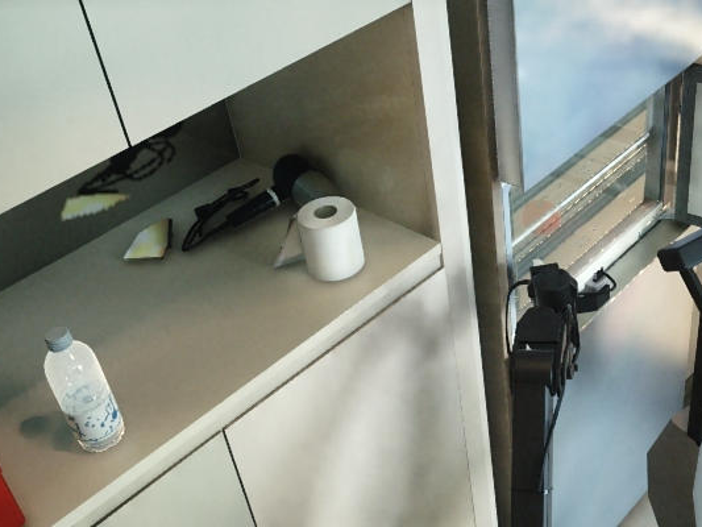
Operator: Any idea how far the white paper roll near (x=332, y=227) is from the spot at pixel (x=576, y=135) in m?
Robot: 0.43
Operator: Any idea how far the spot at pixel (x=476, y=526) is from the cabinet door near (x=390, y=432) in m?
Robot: 0.46
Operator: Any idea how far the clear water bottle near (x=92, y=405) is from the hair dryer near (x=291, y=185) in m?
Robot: 0.57
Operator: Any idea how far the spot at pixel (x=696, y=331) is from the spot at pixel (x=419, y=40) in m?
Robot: 1.51
